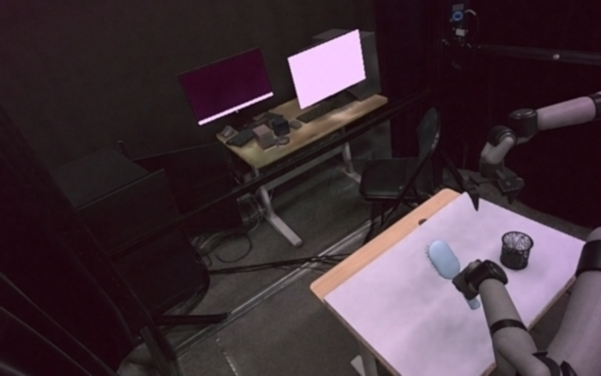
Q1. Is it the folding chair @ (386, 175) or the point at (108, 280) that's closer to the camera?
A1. point at (108, 280)

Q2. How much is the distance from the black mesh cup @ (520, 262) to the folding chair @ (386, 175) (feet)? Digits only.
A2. 3.4

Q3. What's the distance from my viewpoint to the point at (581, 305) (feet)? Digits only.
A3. 1.9

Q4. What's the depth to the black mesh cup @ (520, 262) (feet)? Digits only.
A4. 3.9

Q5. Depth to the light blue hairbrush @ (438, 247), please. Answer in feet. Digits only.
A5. 3.4

